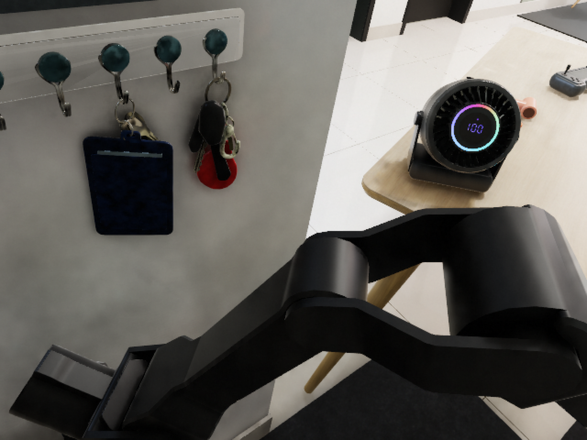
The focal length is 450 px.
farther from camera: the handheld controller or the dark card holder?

the handheld controller

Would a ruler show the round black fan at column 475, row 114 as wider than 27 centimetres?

no

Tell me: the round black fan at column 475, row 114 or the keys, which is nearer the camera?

the keys

